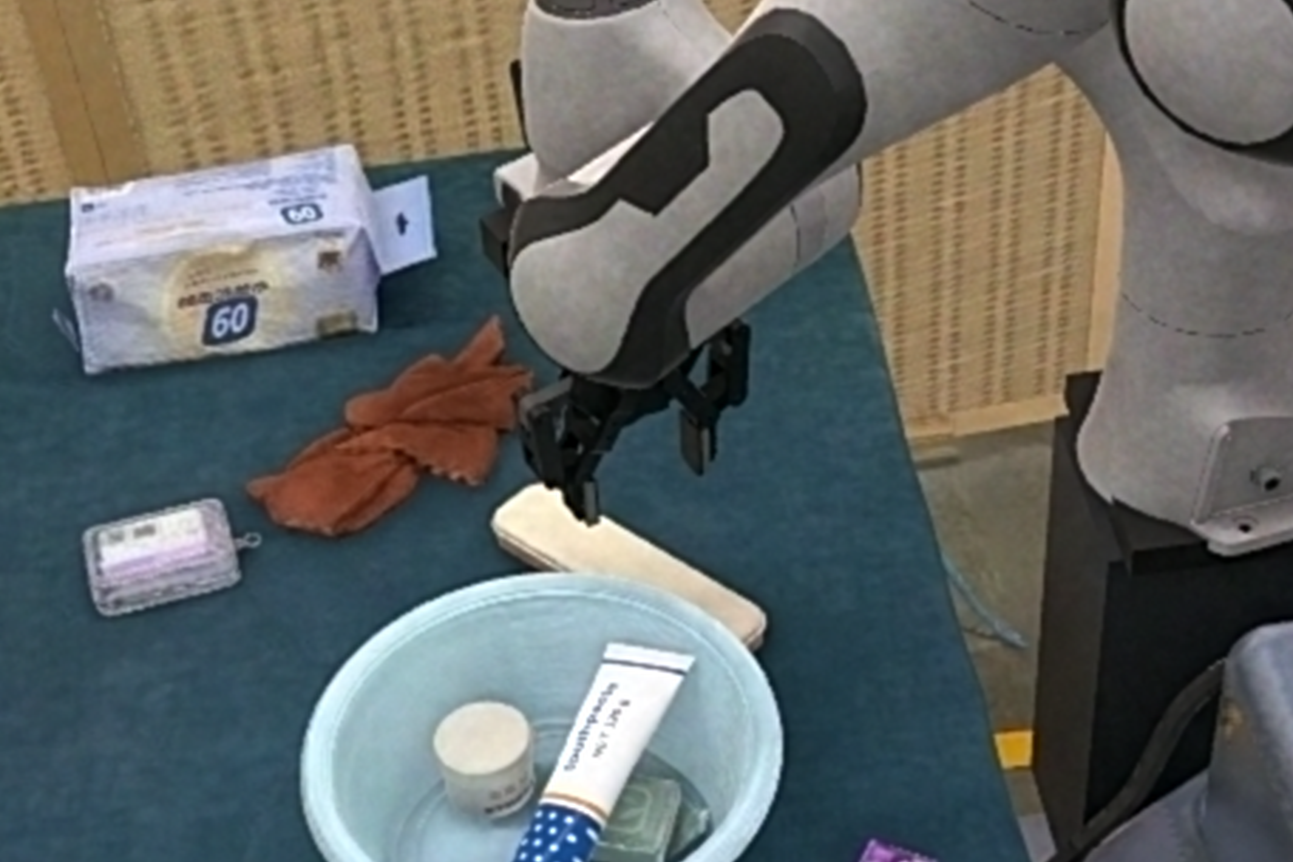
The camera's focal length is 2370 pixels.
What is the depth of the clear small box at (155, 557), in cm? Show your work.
Physical span: about 10.8 cm
Opposite edges: (88, 574), (255, 533)
Span in the image = sqrt((255 - 88)^2 + (574 - 533)^2) = 172 px
Distance = focal length * physical span / span in the image = 2370 * 10.8 / 172 = 148.8 cm
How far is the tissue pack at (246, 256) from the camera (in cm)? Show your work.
Physical span: about 25.4 cm
Opposite edges: (68, 285), (433, 226)
Span in the image = sqrt((433 - 68)^2 + (285 - 226)^2) = 370 px
Distance = focal length * physical span / span in the image = 2370 * 25.4 / 370 = 162.7 cm
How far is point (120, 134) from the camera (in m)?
2.166
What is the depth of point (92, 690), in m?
1.440
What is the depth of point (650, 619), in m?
1.343
